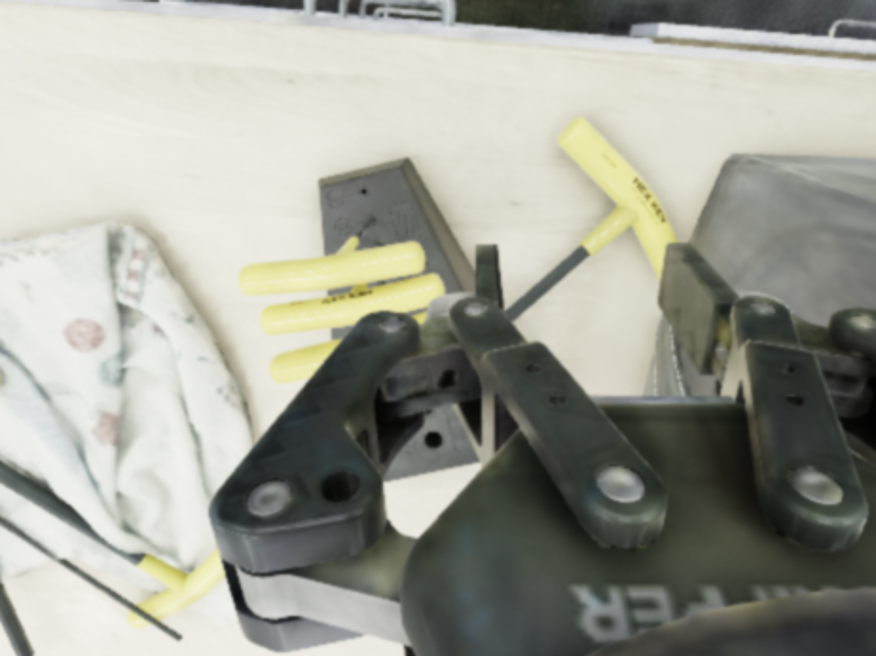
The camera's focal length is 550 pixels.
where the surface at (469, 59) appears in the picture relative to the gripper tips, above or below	above
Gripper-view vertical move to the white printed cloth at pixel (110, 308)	down
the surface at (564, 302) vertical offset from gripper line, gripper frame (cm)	down 10
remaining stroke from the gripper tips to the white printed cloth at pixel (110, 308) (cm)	13
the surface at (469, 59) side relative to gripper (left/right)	left
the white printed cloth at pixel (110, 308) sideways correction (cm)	left 25
